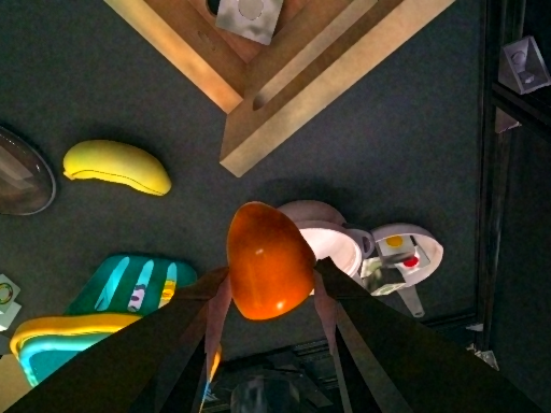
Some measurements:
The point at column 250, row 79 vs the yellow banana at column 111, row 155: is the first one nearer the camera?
yes
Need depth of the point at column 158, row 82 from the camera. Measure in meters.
Along the camera's viewing axis, the point at column 158, row 82 is 0.253 meters out.
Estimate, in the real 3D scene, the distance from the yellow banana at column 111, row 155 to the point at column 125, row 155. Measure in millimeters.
Straight-line distance, the yellow banana at column 111, row 155 to the point at column 125, row 155: 11 millimeters.
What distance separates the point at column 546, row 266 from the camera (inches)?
The range from the camera to the point at column 546, row 266 is 12.2 inches.
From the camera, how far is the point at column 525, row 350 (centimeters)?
The range from the camera to the point at column 525, row 350 is 43.6 centimeters.
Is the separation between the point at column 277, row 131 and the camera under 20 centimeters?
yes
